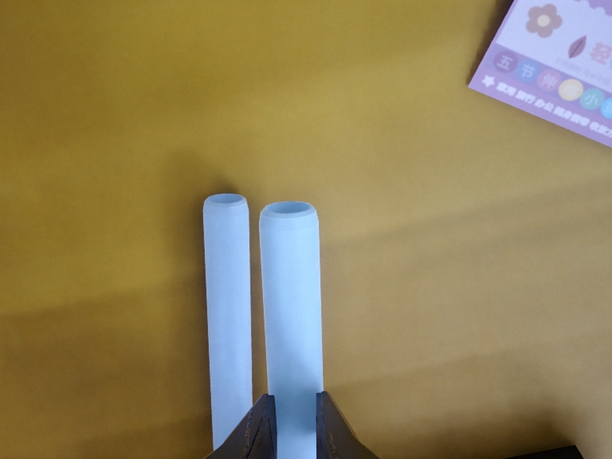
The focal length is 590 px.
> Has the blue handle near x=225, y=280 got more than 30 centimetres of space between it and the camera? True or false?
False
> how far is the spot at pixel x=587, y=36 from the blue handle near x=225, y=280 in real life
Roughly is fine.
12 centimetres
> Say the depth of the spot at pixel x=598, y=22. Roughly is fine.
16 centimetres
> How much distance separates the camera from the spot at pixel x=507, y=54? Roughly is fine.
16 centimetres
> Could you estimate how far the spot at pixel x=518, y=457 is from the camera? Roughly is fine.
21 centimetres
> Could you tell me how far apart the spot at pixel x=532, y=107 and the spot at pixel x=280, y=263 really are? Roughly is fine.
9 centimetres
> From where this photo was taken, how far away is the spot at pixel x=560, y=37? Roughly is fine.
16 centimetres
